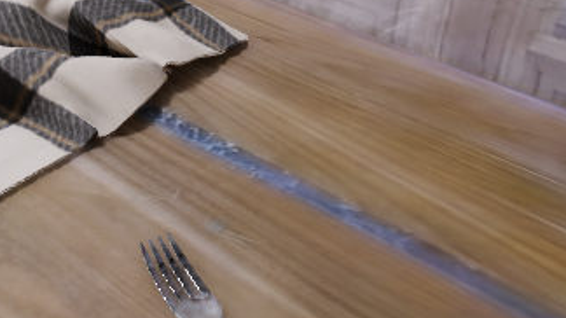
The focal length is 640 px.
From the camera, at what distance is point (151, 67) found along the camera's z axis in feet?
1.728

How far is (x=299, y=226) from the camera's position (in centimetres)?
41.4

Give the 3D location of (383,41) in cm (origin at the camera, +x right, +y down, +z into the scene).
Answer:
(10.3, -12.1, 66.0)

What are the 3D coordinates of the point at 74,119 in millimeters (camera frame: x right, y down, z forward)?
(-154, -29, 469)

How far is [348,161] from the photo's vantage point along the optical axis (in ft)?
1.569

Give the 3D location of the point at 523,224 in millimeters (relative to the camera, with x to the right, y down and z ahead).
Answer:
(163, 45, 433)

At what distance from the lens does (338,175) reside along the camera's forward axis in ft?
1.519

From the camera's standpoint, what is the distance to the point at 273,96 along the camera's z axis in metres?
0.549

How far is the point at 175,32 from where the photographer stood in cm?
59.3

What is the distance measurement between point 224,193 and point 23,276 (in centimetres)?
13.9

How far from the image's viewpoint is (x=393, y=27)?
0.648 m

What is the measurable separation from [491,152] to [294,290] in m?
0.222

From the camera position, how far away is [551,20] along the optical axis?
0.557m

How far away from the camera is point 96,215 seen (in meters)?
0.408
